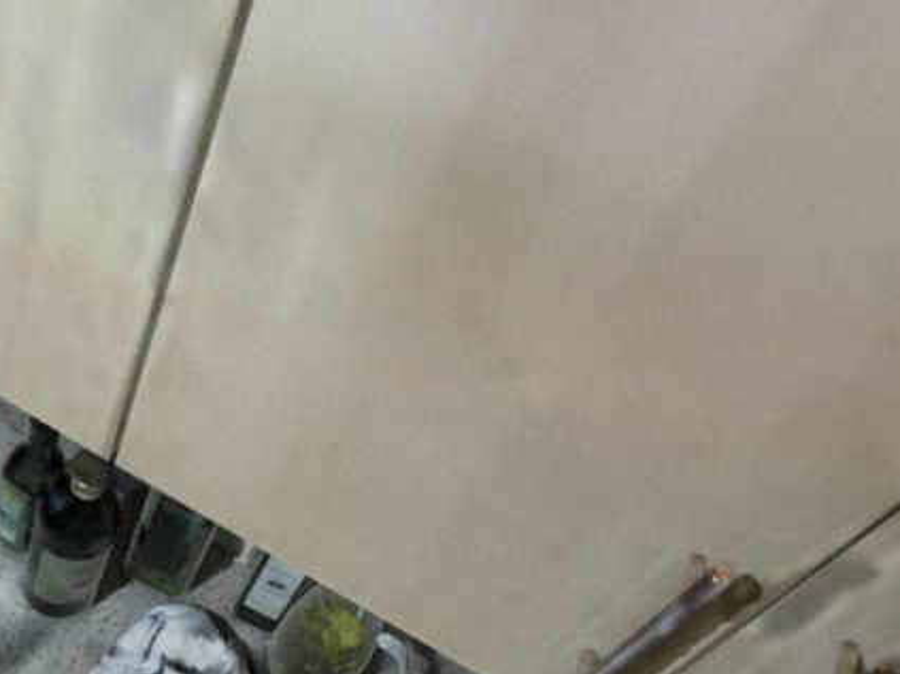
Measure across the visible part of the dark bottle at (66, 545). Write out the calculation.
Actual size ≈ 7.5 cm
Edge pixels: (32, 537), (108, 556)
Size in the image = √((108 − 32)² + (556 − 537)²) = 78 px
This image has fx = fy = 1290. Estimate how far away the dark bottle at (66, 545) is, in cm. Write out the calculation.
Depth = focal length × actual size ÷ size in the image = 1290 × 7.5 ÷ 78 = 124.0 cm
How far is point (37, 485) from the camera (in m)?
1.280
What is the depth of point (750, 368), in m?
0.567
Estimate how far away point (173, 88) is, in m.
0.585
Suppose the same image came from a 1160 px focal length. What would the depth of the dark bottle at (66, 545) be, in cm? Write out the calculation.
Depth = focal length × actual size ÷ size in the image = 1160 × 7.5 ÷ 78 = 111.5 cm
